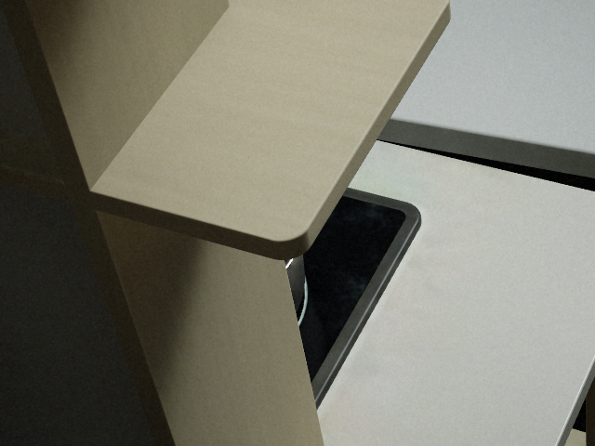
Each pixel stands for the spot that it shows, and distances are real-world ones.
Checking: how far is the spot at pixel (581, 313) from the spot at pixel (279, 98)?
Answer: ~12.4 inches
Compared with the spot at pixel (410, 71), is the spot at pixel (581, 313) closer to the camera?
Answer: no
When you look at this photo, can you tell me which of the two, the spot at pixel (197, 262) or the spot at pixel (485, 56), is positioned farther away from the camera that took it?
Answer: the spot at pixel (485, 56)
